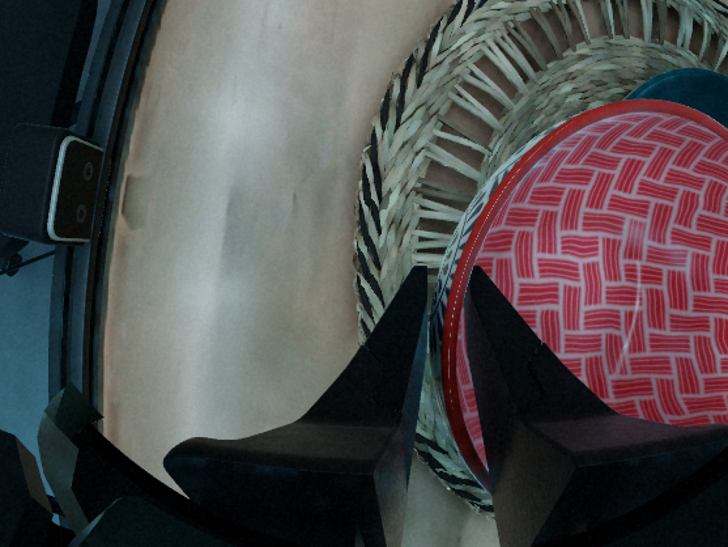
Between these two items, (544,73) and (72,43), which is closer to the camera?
(544,73)

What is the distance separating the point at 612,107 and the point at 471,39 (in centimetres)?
15.2

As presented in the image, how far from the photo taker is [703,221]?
13.7cm

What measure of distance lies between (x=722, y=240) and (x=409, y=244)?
136mm

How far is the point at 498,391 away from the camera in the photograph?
89 millimetres

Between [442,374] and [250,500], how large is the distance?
0.169ft

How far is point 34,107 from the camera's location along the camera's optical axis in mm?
492

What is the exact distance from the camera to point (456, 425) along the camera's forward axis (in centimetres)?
10.3

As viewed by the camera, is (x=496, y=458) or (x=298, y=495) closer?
(x=298, y=495)

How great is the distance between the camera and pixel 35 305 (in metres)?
0.959

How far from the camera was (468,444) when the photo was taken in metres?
0.104

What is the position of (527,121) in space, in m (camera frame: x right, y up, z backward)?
(0.083, 0.077, -0.232)

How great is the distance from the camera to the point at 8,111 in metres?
0.488

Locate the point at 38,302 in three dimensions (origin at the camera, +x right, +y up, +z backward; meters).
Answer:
(-0.745, -0.096, -0.959)

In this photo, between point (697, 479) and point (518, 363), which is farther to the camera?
point (518, 363)

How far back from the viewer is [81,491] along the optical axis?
1.5 centimetres

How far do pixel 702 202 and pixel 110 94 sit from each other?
0.799 feet
